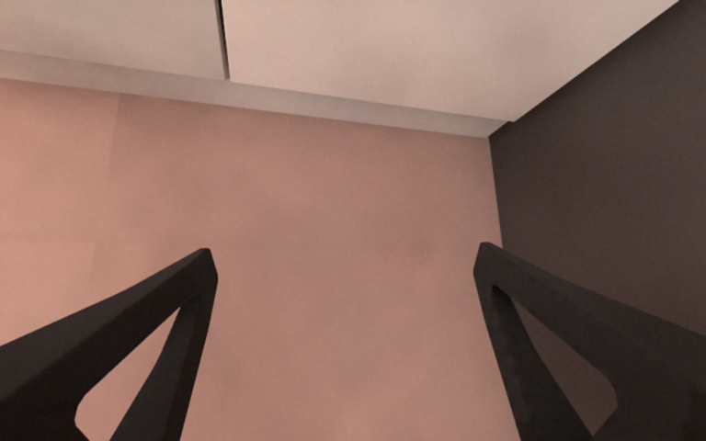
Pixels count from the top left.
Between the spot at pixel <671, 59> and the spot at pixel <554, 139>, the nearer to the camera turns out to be the spot at pixel <671, 59>.
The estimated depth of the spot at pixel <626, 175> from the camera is thirty-seven centimetres.
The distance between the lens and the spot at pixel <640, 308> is thirty-five centimetres.
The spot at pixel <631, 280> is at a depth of thirty-six centimetres.
